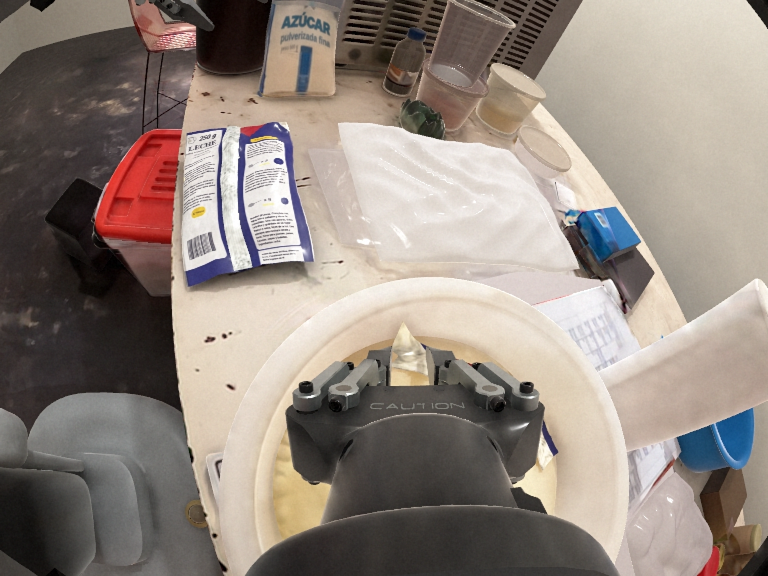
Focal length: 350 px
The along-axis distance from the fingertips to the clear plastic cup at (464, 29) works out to 19 centimetres.
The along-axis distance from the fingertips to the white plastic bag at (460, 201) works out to 18 centimetres.
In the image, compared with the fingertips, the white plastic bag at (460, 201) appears higher.
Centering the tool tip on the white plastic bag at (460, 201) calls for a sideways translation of 7 centimetres right.
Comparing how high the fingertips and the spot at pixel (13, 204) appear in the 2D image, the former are lower.
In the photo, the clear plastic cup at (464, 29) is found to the right of the gripper.
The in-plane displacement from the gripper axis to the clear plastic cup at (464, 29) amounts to 8 centimetres right and 38 centimetres up.
